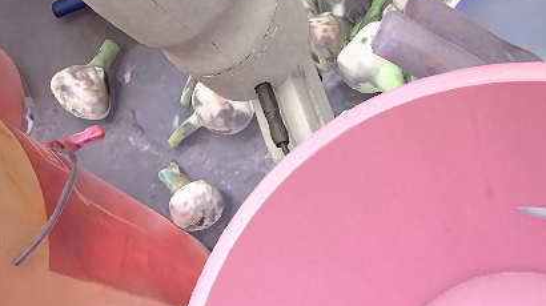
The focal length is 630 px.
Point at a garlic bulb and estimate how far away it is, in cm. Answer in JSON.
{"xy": [71, 85], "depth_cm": 68.1}
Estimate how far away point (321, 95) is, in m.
0.48
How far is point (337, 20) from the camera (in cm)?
59.9
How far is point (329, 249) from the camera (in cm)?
38.2
